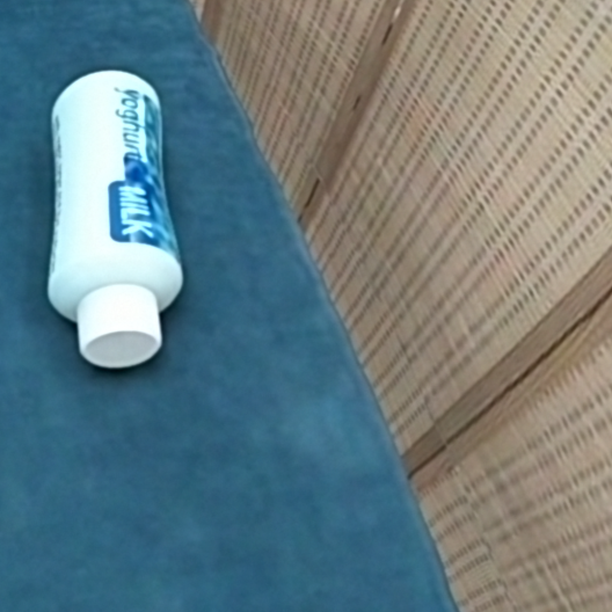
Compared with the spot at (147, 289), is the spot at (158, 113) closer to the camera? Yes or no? no
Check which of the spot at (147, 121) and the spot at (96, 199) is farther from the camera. spot at (147, 121)
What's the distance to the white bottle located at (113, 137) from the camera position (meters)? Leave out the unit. 0.335
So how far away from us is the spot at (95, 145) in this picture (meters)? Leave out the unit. 0.331
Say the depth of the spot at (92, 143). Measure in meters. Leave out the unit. 0.333
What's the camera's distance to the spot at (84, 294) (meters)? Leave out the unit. 0.299
